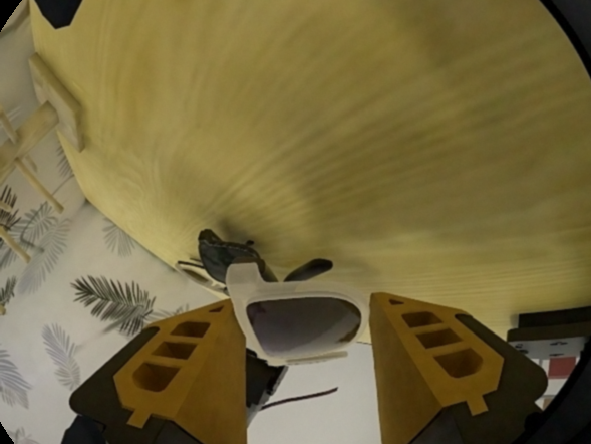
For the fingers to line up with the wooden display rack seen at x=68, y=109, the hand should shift 0.205 m left.
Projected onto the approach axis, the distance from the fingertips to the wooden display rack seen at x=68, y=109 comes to 0.106 m.
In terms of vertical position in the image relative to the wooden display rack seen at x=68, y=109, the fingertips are further down.
